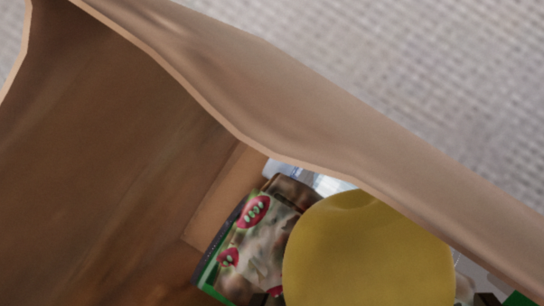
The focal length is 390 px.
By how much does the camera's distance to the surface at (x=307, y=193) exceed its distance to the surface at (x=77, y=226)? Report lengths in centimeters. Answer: 10.2
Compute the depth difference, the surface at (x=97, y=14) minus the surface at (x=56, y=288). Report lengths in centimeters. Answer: -10.5
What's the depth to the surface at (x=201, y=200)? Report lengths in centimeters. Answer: 31.1
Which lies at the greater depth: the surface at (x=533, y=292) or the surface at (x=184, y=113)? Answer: surface at (x=184, y=113)
